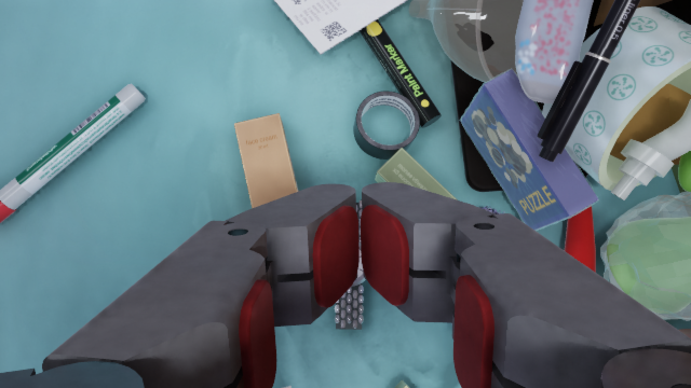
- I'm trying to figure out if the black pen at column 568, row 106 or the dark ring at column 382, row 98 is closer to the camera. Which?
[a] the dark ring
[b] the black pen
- [b]
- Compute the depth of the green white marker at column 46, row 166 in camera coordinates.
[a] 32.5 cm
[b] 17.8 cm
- [a]
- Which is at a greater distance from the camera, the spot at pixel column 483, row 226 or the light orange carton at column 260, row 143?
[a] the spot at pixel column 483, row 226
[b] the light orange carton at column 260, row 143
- [b]
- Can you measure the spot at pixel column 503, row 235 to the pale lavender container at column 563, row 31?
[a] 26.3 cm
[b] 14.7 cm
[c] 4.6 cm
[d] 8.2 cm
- [b]
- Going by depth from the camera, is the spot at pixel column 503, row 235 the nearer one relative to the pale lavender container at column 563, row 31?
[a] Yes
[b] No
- [a]
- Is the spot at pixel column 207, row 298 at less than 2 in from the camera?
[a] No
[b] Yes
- [a]
